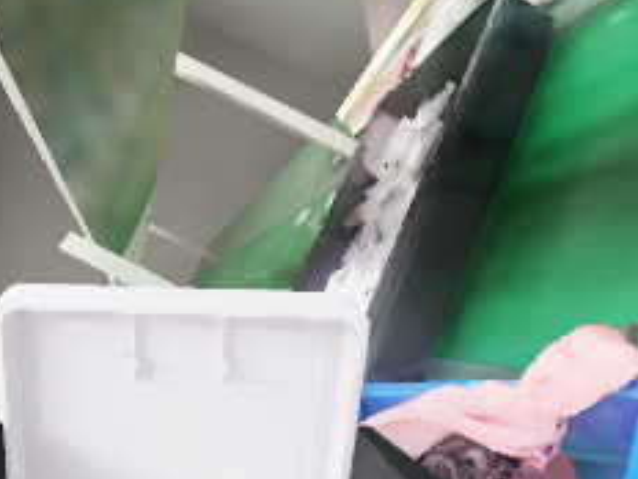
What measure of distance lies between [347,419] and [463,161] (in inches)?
22.78

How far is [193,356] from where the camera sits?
0.352ft

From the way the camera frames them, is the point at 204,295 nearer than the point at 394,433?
Yes

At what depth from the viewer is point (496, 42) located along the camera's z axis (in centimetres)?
70.6

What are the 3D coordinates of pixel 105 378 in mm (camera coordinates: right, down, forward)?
(-43, 28, 104)

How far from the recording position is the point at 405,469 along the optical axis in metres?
0.09

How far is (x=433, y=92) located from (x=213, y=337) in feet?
2.90

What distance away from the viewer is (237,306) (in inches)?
3.87

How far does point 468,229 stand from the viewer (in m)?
0.65

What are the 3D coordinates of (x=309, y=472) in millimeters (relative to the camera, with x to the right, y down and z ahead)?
(-4, 48, 118)

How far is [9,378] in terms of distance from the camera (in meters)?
0.09

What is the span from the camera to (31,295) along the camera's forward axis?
0.297 feet

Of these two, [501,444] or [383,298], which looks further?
[383,298]

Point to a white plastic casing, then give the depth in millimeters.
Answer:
(144, 444), 110 millimeters

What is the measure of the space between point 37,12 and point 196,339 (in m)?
0.33

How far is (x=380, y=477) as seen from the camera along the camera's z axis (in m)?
0.10

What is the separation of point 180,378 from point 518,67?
2.227 ft

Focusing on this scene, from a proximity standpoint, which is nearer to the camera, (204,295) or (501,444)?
(204,295)
